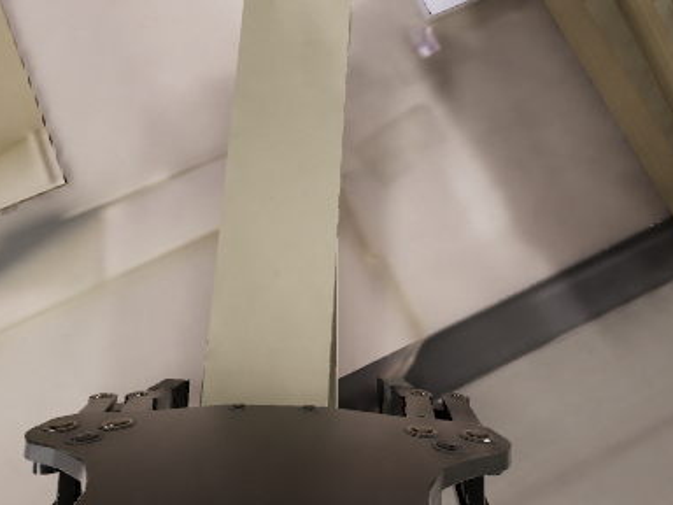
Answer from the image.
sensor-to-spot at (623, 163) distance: 17.6 cm.
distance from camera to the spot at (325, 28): 12.8 cm.
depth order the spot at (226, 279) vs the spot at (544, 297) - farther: The spot at (544, 297).
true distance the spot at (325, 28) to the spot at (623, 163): 14.5 cm.
